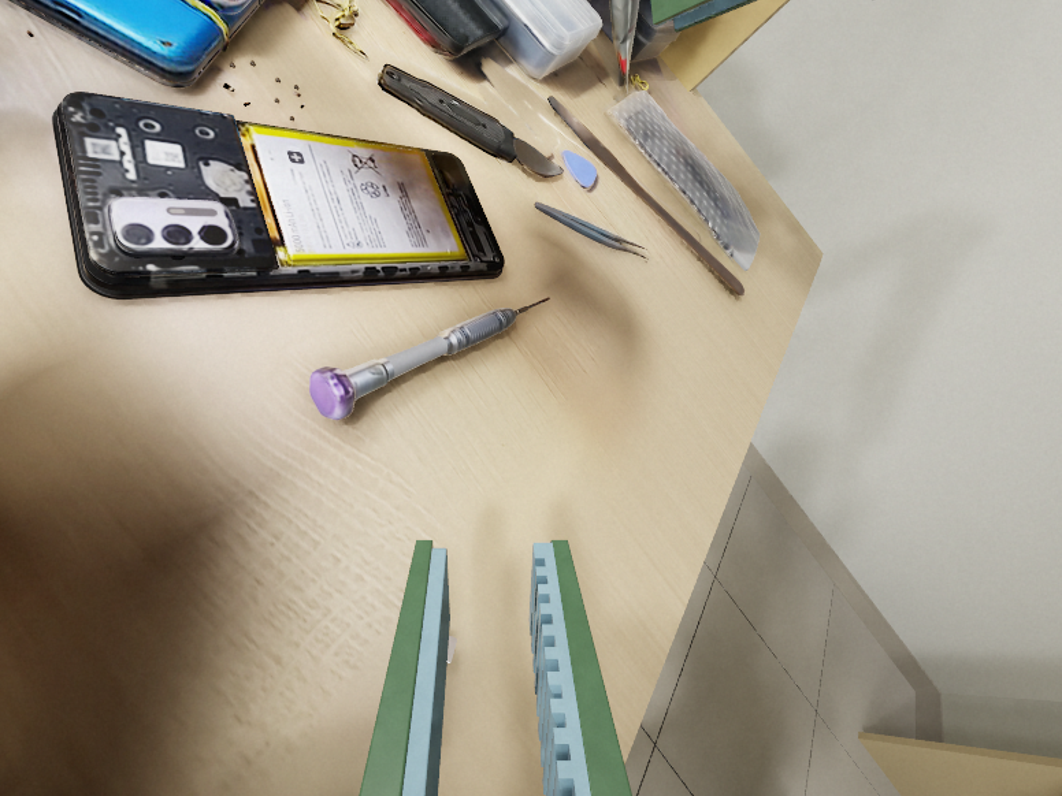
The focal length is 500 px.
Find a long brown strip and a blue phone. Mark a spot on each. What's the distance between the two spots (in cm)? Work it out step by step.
Long brown strip: pixel (623, 174), depth ≈ 37.5 cm
Blue phone: pixel (156, 18), depth ≈ 19.0 cm
Offset in the image plane ≈ 23.0 cm
Depth offset = 37.5 - 19.0 = 18.5 cm
Distance = sqrt(offset in the image plane^2 + depth offset^2) = sqrt(23.0^2 + 18.5^2) = 29.5 cm
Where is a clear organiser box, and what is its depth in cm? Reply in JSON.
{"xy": [556, 25], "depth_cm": 33.8}
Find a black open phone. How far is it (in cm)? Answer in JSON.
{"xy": [360, 196], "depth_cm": 20.9}
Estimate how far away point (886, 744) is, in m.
1.37
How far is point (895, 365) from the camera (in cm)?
132.2
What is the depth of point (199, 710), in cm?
12.0
